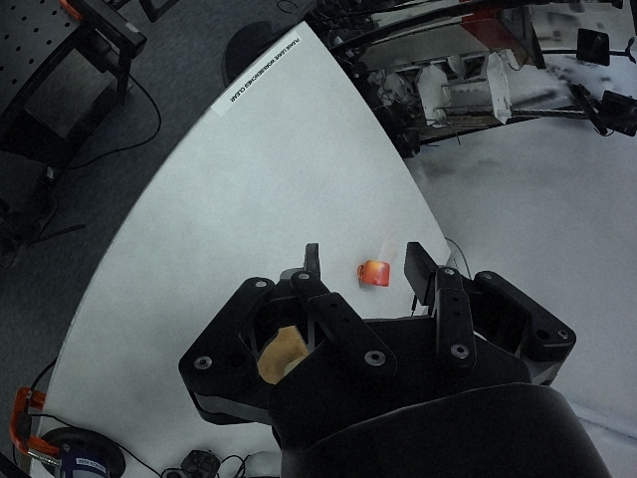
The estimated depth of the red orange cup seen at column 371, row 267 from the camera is 0.551 m.
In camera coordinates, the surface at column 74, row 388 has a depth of 0.261 m.
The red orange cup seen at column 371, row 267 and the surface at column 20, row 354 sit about 1.388 m from each other.
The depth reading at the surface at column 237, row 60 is 1.019 m.
